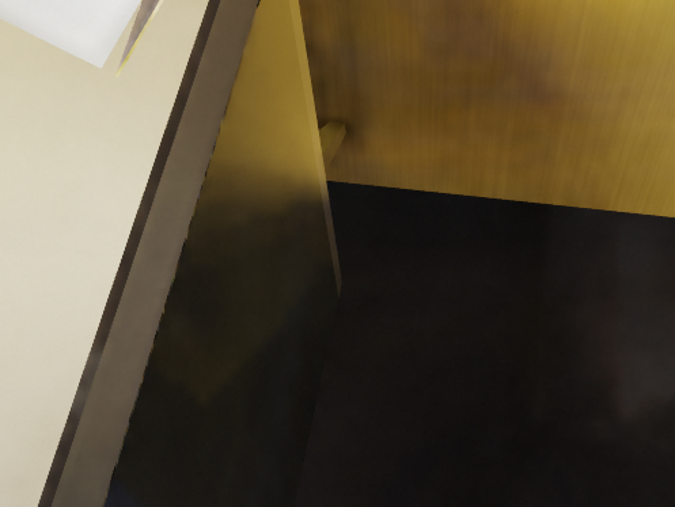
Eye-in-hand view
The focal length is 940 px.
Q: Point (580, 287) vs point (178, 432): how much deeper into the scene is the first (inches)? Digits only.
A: 17.5
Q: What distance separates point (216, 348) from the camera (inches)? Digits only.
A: 14.8
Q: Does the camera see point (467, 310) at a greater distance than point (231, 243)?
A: Yes
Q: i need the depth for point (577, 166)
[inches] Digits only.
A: 27.7
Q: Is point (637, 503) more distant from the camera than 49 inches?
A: No
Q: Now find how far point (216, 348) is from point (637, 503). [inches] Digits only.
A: 17.2
